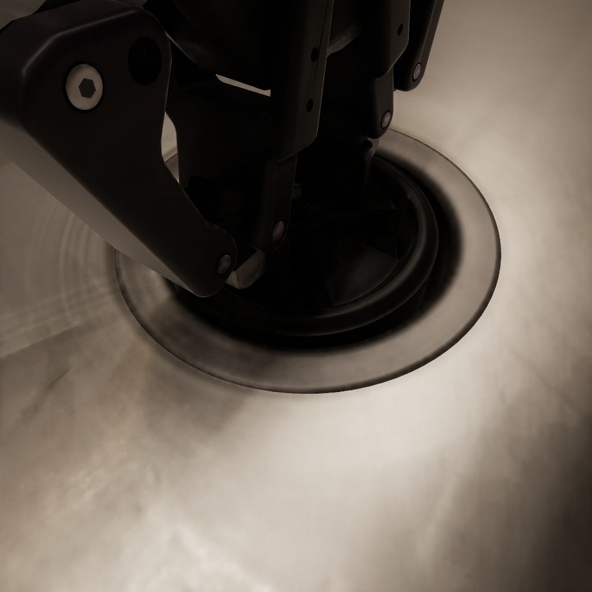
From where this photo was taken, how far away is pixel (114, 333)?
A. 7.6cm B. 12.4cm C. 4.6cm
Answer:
B
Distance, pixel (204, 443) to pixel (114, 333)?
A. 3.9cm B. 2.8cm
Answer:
A
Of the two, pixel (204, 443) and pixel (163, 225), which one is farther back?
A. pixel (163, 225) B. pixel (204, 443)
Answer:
B
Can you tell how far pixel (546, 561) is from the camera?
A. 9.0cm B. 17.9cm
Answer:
A
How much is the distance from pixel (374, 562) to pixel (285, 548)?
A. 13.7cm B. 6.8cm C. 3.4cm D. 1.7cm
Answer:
D
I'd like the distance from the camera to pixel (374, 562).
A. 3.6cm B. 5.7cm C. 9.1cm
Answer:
C
